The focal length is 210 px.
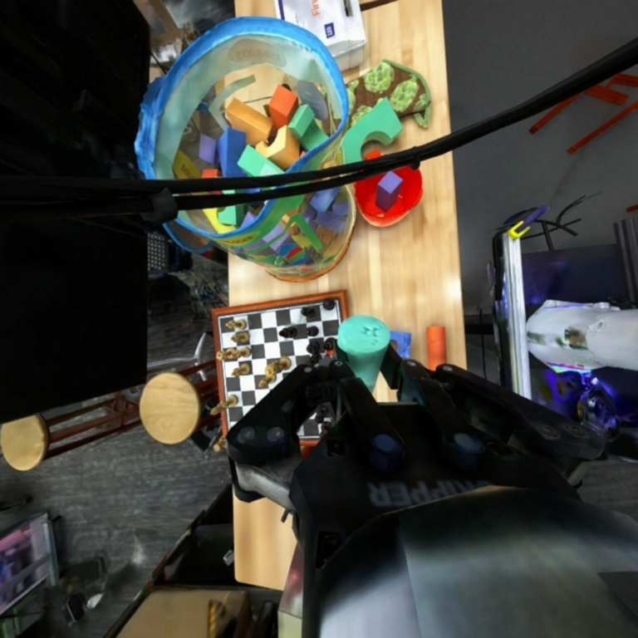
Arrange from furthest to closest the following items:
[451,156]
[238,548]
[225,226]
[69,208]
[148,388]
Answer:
1. [148,388]
2. [238,548]
3. [451,156]
4. [225,226]
5. [69,208]

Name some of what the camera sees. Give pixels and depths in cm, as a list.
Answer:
- stool (34, 434): 113.2 cm

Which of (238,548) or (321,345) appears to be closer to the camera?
(321,345)

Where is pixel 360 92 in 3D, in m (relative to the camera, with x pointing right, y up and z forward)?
(0.102, 0.563, 0.513)

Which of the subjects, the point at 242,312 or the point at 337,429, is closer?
the point at 337,429

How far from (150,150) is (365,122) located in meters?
0.442

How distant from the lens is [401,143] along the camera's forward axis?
0.511 meters

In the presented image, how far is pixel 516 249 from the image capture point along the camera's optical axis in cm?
54.3

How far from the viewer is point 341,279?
52.7 centimetres

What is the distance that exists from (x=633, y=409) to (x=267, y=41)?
1.060 m

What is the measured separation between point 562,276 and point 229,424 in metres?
0.967

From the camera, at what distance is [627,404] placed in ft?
1.671

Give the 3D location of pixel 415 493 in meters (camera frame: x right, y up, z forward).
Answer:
(0.027, -0.049, 0.058)

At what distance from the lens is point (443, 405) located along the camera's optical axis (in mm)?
81

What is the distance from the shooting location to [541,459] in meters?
0.072

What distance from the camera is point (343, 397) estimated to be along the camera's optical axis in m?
0.092

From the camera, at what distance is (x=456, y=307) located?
0.477m

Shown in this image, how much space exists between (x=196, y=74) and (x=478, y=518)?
53.4 centimetres
